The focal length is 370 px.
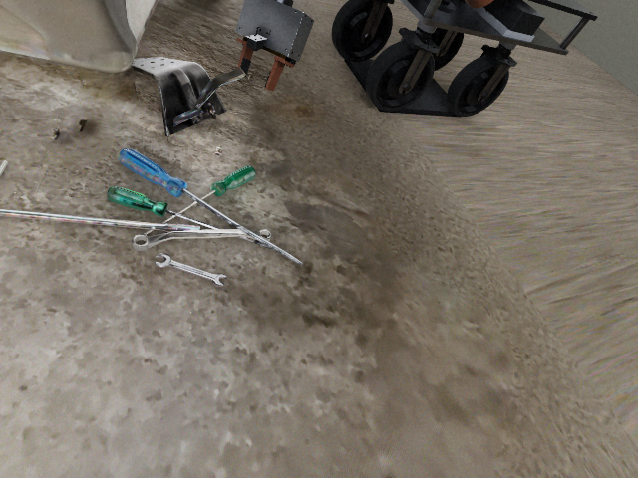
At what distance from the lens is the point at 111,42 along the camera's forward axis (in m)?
0.52

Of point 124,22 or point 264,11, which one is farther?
point 264,11

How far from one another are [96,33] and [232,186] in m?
0.30

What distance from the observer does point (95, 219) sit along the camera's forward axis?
0.56 metres

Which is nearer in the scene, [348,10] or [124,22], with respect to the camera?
[124,22]

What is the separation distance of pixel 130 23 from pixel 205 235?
0.35 meters

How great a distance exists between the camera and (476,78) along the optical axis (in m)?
1.09

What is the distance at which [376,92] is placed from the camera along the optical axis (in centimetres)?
97.9

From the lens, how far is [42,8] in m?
0.48

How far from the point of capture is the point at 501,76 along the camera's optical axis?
1074 millimetres

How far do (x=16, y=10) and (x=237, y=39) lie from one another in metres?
0.39

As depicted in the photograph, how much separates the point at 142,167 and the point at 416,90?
0.77m

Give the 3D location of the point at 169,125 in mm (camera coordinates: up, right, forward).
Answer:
(223, -294, 725)

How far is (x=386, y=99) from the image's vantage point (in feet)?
3.44

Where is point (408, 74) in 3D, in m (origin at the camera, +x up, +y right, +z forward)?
(0.424, 0.229, 0.944)

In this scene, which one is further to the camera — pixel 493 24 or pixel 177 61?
pixel 493 24

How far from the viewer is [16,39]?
1.610 feet
